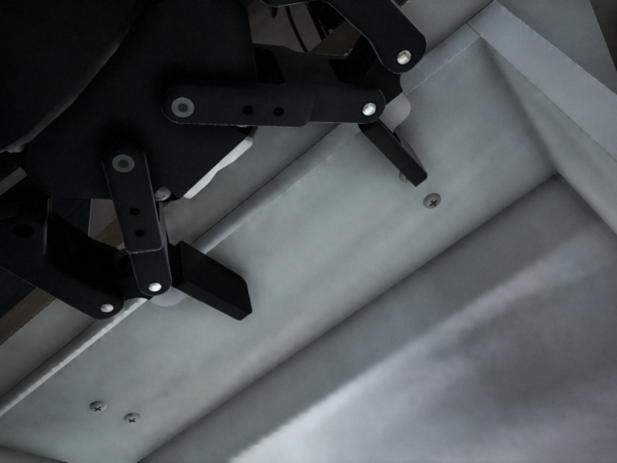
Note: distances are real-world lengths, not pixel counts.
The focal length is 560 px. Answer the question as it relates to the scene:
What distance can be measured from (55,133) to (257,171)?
8.5 centimetres

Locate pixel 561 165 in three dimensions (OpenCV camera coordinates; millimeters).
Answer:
(105, -27, 227)

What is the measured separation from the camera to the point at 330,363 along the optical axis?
10.89 inches

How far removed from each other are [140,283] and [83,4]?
10.6 centimetres

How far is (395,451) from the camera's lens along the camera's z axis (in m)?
0.23

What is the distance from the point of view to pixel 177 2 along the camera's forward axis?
14.6cm

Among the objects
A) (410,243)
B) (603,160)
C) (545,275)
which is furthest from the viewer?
(410,243)

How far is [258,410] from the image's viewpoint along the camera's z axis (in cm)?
29.1

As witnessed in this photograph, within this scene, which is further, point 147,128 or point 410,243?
point 410,243

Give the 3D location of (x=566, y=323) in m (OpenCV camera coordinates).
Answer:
(0.100, 0.036, 0.212)

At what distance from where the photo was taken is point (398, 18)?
0.16m

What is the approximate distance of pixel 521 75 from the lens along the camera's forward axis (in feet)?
0.57

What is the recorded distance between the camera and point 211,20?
0.495ft

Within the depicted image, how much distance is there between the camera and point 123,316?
0.25m

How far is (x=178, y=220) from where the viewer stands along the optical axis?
238 mm

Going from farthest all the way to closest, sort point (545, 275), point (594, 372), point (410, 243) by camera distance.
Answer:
1. point (410, 243)
2. point (545, 275)
3. point (594, 372)

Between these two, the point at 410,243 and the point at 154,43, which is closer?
the point at 154,43

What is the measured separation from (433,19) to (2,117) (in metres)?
0.14

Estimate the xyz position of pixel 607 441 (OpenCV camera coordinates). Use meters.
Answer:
(0.101, 0.071, 0.183)

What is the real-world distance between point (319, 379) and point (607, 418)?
132 millimetres

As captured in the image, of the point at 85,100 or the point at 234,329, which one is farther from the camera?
the point at 234,329

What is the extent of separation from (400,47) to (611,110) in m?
0.06

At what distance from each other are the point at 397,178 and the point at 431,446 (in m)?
0.11
